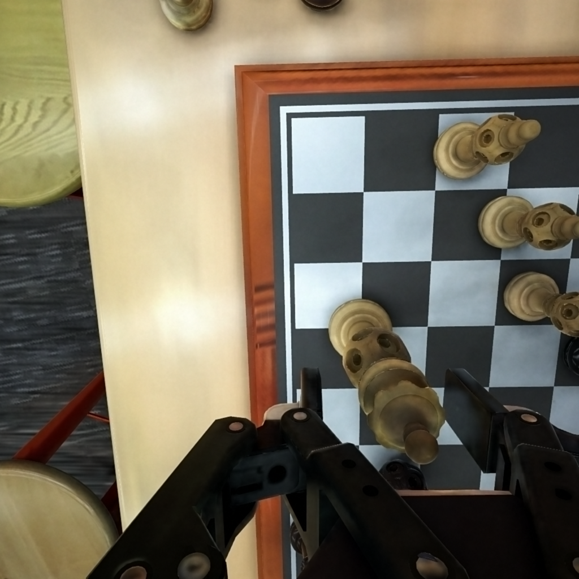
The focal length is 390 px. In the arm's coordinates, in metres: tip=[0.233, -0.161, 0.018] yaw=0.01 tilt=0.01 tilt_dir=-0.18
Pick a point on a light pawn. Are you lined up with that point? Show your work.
Light pawn: pixel (534, 303)
Spot straight below the gripper: (376, 378)
Gap right in the image ≈ 0.094 m
Gap up in the image ≈ 0.021 m
Image right, in the arm's axes = (cos(yaw), sin(yaw)) = (cos(0.01), sin(0.01)) = (1.000, 0.010)
Image up, in the arm's axes = (-sin(yaw), cos(yaw)) = (-0.010, 1.000)
Move = gap right × image right + gap up × image up = 0.094 × (1.000, 0.010) + 0.021 × (-0.010, 1.000) = (0.094, 0.022) m
New position = tip + move = (0.233, -0.161) + (0.094, 0.022) = (0.327, -0.139) m
Length of the move = √(0.094² + 0.022²) = 0.097 m
Lined up (within 0.02 m)? 0.097 ≥ 0.02, so no
